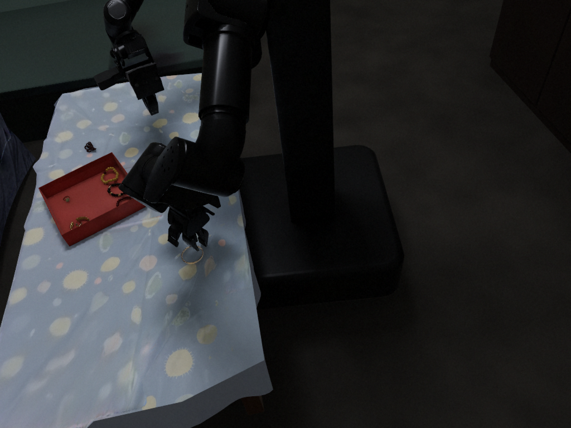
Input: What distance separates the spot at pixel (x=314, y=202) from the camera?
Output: 1.46 metres
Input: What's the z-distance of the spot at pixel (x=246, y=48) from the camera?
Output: 0.81 metres
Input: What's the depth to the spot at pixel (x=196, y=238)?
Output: 1.20 metres
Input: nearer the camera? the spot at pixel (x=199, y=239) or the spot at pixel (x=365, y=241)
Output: the spot at pixel (x=199, y=239)
